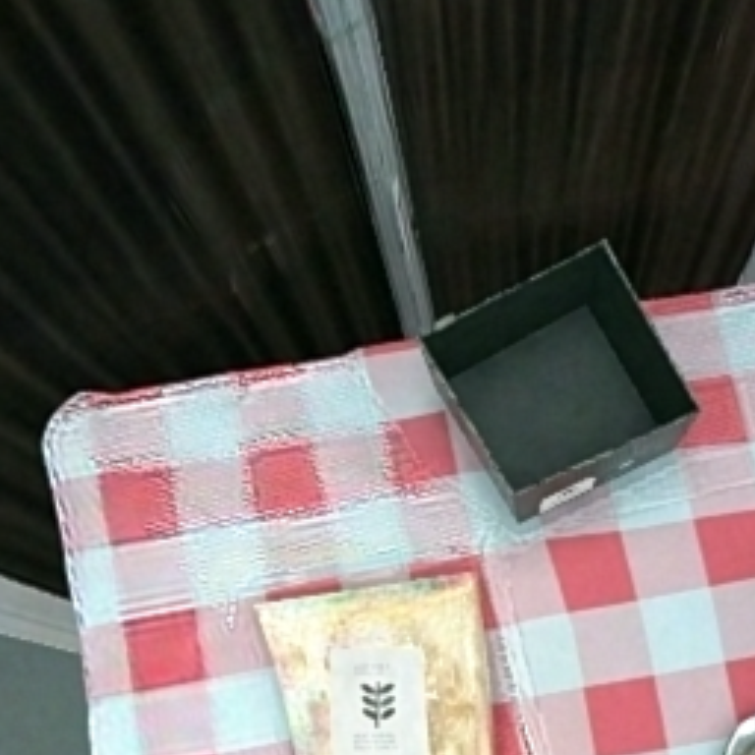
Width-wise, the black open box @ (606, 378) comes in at 11.5 centimeters.
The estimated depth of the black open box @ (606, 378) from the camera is 67.6 centimeters.
